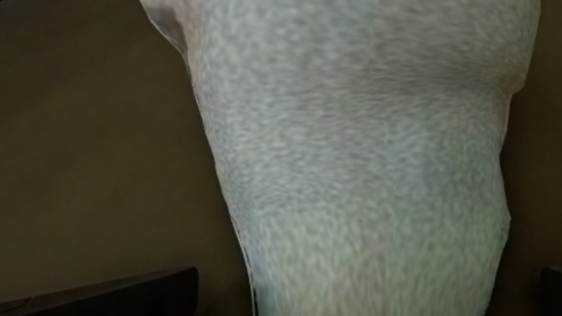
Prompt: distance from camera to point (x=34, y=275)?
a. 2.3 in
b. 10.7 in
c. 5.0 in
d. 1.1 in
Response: c. 5.0 in

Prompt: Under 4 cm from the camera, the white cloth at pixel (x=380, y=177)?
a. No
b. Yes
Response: a. No

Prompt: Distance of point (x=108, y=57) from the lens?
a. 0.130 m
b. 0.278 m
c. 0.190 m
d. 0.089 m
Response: c. 0.190 m

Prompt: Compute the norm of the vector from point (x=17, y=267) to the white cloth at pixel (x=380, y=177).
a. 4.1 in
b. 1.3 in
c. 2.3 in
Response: a. 4.1 in

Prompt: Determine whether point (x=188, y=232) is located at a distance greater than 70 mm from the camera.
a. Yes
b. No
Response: a. Yes

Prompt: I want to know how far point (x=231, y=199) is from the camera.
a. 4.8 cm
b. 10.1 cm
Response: b. 10.1 cm

